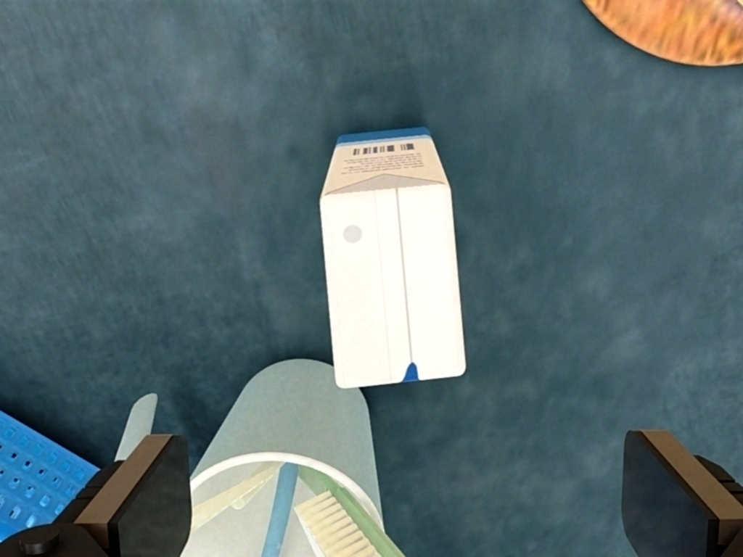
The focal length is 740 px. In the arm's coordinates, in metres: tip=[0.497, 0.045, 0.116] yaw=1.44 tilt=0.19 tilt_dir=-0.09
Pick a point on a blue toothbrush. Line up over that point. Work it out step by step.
Blue toothbrush: at (278, 532)
Spot straight below the gripper: (395, 303)
Error right in the image ≈ -0.048 m
Error up in the image ≈ -0.111 m
Image right, in the arm's axes = (cos(yaw), sin(yaw)) = (cos(1.44), sin(1.44)) = (0.130, 0.991)
Image up, in the arm's axes = (-sin(yaw), cos(yaw)) = (-0.991, 0.130)
Move = error right * image right + error up * image up = -0.048 * (0.130, 0.991) + (-0.111) * (-0.991, 0.130) = (0.104, -0.062) m
New position = tip + move = (0.497, 0.045) + (0.104, -0.062) = (0.601, -0.017) m
Length of the move = sqrt(0.104^2 + (-0.062)^2) = 0.121 m
Lined up before the move (within 0.02 m)? 0.121 >= 0.02, so no
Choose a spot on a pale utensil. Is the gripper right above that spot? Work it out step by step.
Pale utensil: at (218, 505)
Spot straight below the gripper: (395, 303)
Error right in the image ≈ -0.058 m
Error up in the image ≈ -0.062 m
Image right, in the arm's axes = (cos(yaw), sin(yaw)) = (cos(1.44), sin(1.44)) = (0.130, 0.991)
Image up, in the arm's axes = (-sin(yaw), cos(yaw)) = (-0.991, 0.130)
Move = error right * image right + error up * image up = -0.058 * (0.130, 0.991) + (-0.062) * (-0.991, 0.130) = (0.054, -0.066) m
New position = tip + move = (0.497, 0.045) + (0.054, -0.066) = (0.551, -0.021) m
Length of the move = sqrt(0.054^2 + (-0.066)^2) = 0.085 m
Lined up (within 0.02 m)? 0.085 >= 0.02, so no
